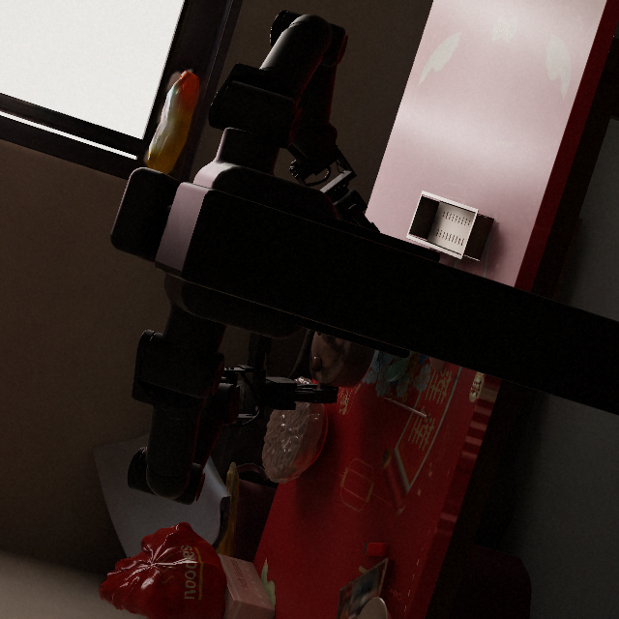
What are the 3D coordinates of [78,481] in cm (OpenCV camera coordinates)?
(-55.0, 40.9, 534.9)

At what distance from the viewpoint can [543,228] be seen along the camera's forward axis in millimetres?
3962

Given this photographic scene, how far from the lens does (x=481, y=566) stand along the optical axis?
16.846 ft

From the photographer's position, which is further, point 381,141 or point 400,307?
point 381,141

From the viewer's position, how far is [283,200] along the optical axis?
12.105ft

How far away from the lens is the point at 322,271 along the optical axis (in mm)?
3537

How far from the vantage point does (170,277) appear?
3.791 m

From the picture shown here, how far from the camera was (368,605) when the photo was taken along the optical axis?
13.374ft

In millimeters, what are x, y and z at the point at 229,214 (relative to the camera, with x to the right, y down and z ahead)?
(-124, -148, 3475)

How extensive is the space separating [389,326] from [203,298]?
31.7 centimetres

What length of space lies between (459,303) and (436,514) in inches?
20.56

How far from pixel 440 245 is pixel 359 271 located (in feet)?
2.521

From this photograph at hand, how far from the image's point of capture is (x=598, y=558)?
4.924 m

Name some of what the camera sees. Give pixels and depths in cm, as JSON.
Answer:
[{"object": "red noodle bag", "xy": [175, 581], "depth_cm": 455.0}, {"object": "utensil caddy", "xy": [429, 211], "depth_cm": 436.4}]

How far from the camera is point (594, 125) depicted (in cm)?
404.4

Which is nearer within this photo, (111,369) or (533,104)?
(533,104)

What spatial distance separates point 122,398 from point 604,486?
118.5 centimetres
